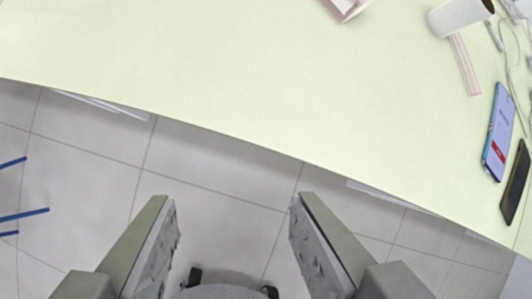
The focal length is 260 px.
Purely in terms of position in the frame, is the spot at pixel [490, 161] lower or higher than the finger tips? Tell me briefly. The spot at pixel [490, 161] is higher in the frame.
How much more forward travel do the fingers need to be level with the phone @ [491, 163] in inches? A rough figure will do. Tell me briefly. 7 inches along the approach axis.
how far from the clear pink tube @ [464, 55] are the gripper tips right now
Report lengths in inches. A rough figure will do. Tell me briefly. 16 inches.
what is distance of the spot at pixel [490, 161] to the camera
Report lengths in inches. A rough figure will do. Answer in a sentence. I'd say 10 inches.
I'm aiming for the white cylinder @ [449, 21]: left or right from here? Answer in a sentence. It's right for the white cylinder @ [449, 21].
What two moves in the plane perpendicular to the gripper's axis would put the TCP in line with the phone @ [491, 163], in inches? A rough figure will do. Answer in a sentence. Move 16 inches right and 1 inch down.
